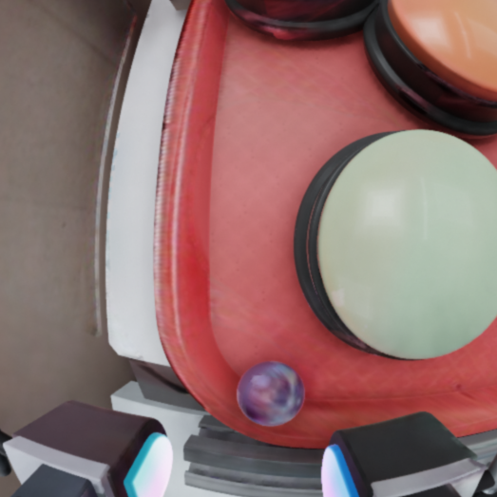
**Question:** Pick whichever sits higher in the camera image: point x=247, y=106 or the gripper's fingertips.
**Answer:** In the camera image, point x=247, y=106 appears higher than the gripper's fingertips.

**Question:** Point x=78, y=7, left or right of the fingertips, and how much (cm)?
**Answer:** Roughly 9.4 cm left for point x=78, y=7.

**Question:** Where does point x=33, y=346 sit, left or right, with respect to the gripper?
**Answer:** Going by the photo, left.

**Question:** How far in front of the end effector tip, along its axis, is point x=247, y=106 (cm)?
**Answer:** Point x=247, y=106 is 5.0 cm ahead.

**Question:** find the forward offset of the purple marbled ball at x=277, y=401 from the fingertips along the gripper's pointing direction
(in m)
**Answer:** That'd be 0.021 m.

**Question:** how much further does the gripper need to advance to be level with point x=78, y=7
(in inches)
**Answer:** Estimated 1.2 in.

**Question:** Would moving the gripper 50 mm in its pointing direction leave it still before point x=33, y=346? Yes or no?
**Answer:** No.

